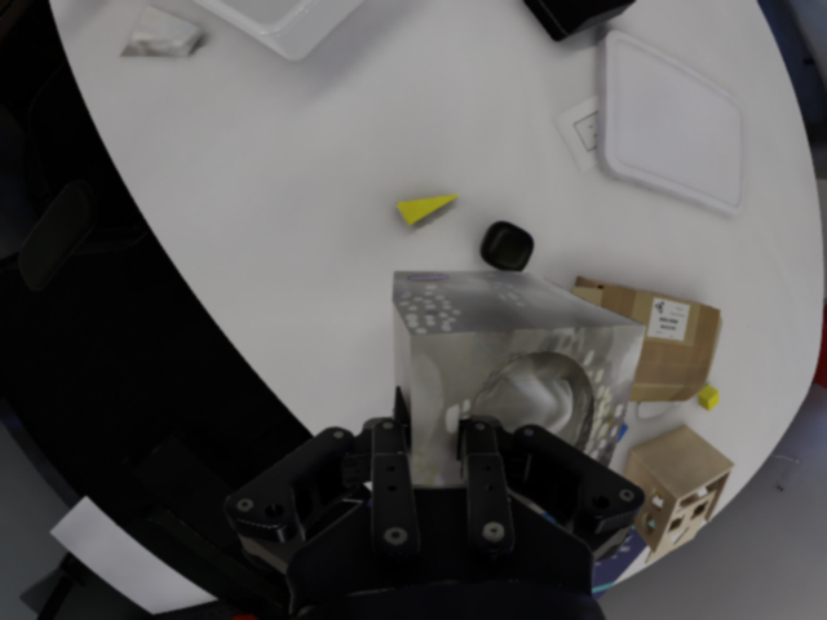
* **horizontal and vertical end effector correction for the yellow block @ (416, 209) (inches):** 0.2 to the left; 3.8 up
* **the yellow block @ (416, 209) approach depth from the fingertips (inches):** 7.8
